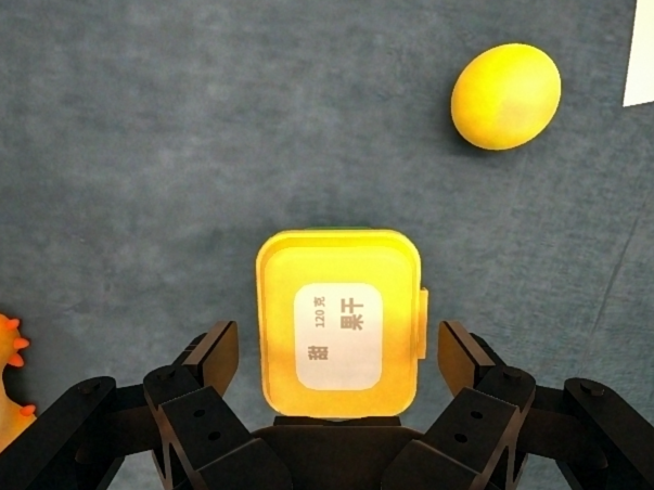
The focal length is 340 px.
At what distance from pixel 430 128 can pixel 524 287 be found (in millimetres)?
118

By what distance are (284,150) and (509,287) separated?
167 millimetres

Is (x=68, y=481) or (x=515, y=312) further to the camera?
(x=515, y=312)

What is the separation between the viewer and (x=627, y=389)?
0.230m

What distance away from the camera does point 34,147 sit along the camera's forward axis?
21.2 centimetres

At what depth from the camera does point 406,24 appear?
0.626ft

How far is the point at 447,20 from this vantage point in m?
0.190

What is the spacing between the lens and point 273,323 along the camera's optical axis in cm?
14.9

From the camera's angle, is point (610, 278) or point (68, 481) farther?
point (610, 278)

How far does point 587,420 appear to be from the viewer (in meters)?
0.083

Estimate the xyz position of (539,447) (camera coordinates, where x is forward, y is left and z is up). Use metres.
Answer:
(0.094, -0.058, -0.055)

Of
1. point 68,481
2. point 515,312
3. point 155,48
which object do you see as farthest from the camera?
point 515,312

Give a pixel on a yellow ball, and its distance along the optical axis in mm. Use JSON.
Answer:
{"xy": [491, 86], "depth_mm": 154}

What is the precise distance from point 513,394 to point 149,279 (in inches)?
8.49

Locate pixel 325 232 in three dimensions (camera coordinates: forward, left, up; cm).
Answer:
(14.9, 0.0, 0.6)

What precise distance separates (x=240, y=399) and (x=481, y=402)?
7.94 inches

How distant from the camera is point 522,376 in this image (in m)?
0.098

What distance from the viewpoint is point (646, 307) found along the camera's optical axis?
0.218 meters
